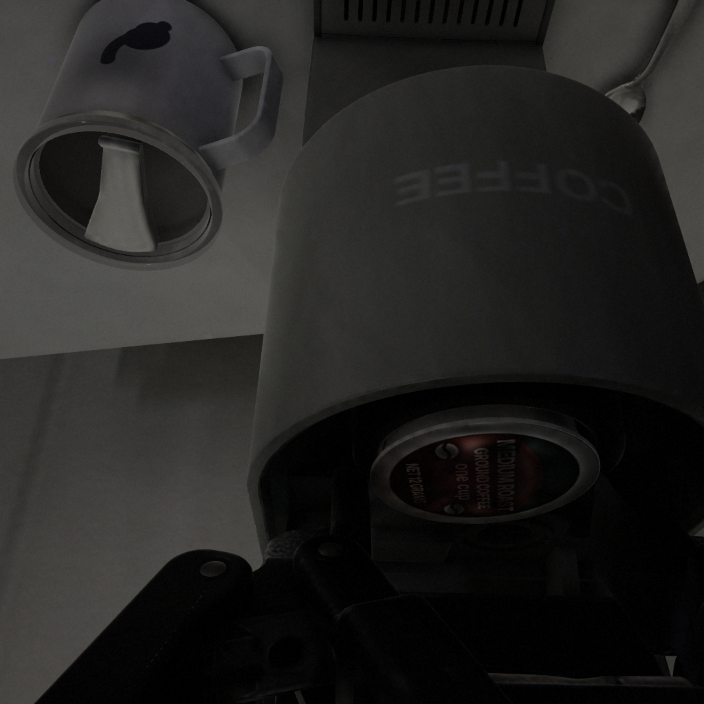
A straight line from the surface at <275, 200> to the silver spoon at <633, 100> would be 0.219m long.
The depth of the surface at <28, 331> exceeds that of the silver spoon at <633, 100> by 0.203m.
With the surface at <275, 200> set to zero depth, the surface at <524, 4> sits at -0.145m.
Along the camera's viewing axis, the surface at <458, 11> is 0.334m out.
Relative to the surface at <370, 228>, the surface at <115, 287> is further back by 0.403m.
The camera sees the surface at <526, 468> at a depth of 0.156m.
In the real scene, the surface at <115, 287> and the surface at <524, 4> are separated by 0.356m, point to point.
